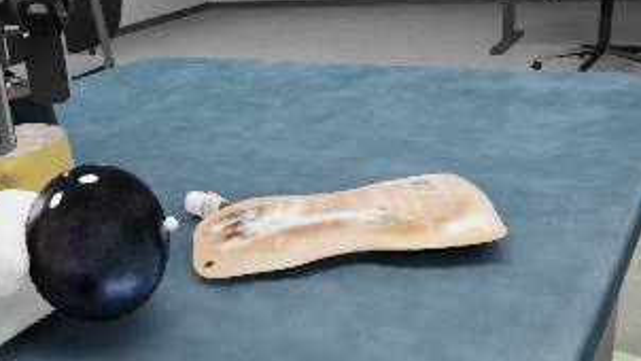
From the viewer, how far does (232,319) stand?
372 millimetres

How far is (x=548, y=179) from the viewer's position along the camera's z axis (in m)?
0.539

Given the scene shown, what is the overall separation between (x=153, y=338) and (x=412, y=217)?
0.171 m

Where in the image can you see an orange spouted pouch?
(315,217)

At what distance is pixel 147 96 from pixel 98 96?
6.9cm

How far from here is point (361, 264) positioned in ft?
1.398

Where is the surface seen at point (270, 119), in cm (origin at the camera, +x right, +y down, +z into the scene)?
(-5.1, -6.1, 71.5)

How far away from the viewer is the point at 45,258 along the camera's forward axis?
1.028 feet

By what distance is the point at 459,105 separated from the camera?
72.8 cm

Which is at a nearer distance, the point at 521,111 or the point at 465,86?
the point at 521,111

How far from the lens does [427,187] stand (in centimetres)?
47.9

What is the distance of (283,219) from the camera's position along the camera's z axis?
0.444 m

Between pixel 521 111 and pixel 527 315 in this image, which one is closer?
pixel 527 315

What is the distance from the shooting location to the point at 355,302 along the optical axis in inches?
15.21

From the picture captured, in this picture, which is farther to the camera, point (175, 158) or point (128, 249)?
point (175, 158)

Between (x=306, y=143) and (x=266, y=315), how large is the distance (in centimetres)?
28.5

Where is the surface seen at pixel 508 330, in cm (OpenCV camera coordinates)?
(8.8, 7.1, 36.2)

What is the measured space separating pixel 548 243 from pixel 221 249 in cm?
19.1
